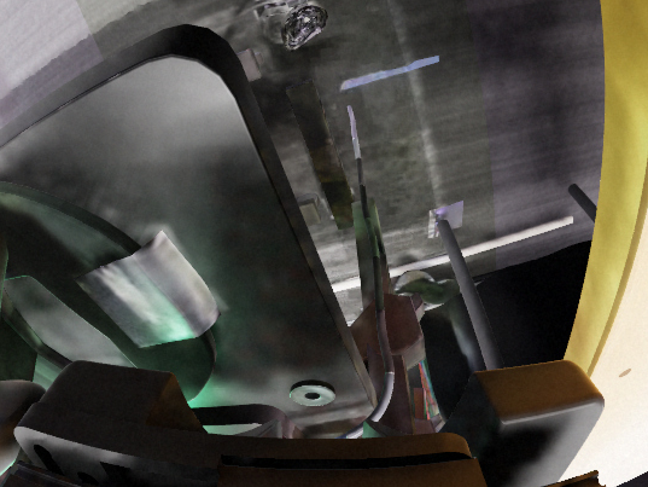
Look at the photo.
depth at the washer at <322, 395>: 162 millimetres.
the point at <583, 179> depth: 1040 millimetres.
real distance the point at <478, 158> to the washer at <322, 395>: 1002 millimetres.
